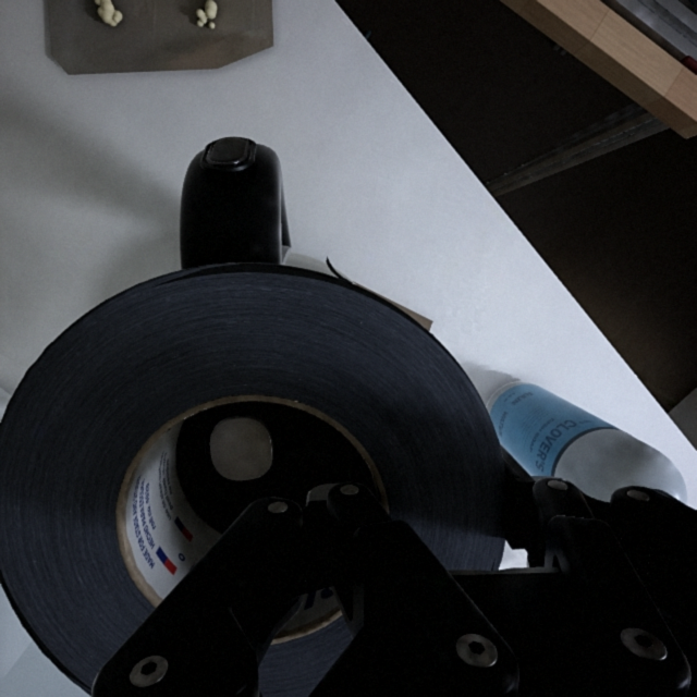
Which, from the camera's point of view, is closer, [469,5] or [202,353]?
[202,353]

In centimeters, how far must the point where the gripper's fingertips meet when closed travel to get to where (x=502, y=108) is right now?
114.3

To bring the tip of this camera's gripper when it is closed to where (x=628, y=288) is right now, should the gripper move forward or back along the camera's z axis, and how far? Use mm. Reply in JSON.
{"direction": "forward", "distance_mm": 1006}

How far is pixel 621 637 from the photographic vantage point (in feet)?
0.23

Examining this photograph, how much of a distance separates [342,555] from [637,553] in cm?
7.3

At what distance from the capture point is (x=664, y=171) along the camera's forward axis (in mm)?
1130

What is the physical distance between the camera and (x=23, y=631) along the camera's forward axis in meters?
0.25

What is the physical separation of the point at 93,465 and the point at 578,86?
1.30 metres

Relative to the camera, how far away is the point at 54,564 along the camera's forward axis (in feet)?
0.44

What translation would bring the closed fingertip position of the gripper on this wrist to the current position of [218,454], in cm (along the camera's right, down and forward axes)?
(-7.7, 0.0, 1.1)

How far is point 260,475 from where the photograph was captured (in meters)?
0.18

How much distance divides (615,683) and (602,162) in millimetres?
1298

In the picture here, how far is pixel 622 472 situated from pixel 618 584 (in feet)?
0.67

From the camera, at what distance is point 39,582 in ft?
0.44

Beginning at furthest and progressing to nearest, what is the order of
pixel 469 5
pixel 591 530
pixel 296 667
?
pixel 469 5, pixel 296 667, pixel 591 530

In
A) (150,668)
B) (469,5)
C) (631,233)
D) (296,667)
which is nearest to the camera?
(150,668)

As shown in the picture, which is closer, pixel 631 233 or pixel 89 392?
pixel 89 392

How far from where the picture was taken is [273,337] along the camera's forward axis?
0.13m

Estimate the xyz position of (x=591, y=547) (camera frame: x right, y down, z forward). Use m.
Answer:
(0.048, 0.039, 0.091)

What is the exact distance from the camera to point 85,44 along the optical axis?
350 millimetres

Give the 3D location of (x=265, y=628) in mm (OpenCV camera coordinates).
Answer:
(-19, 64, 106)

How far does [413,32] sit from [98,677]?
1.25 meters

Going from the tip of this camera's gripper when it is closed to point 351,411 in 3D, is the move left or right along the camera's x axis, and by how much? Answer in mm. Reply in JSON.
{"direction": "left", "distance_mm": 25}

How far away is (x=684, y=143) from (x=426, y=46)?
2.203ft

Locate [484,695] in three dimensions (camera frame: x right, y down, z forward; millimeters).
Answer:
(18, 46, 62)

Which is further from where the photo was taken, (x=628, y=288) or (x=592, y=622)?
(x=628, y=288)

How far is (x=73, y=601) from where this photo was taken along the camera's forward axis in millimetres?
136
